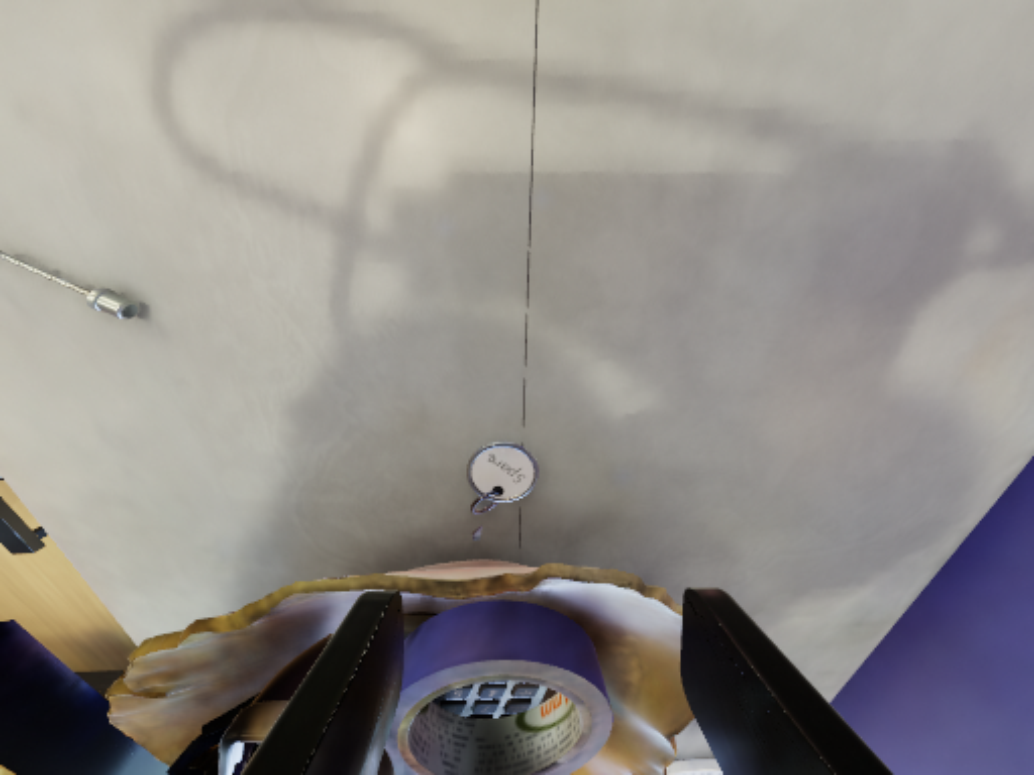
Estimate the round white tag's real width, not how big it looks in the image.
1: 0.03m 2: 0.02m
1: 0.03m
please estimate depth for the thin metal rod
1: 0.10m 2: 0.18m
1: 0.10m
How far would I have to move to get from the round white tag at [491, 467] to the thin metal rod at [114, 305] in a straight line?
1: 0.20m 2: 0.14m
2: 0.14m
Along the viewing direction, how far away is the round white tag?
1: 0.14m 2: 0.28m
1: 0.14m
